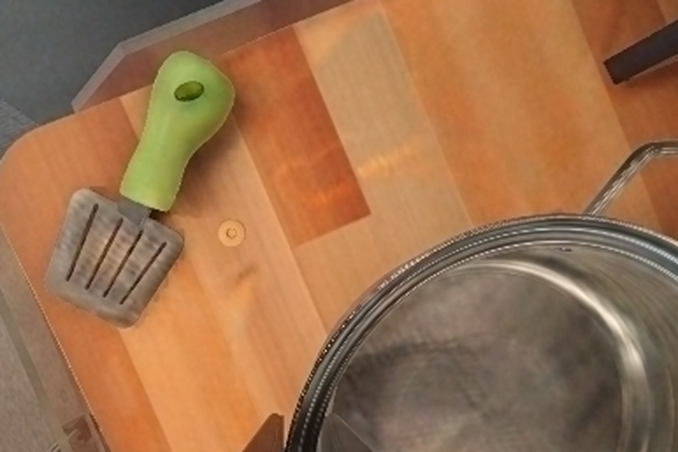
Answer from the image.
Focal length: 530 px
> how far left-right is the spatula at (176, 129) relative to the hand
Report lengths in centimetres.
left: 3.3
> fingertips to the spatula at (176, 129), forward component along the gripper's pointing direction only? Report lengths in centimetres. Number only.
7.2
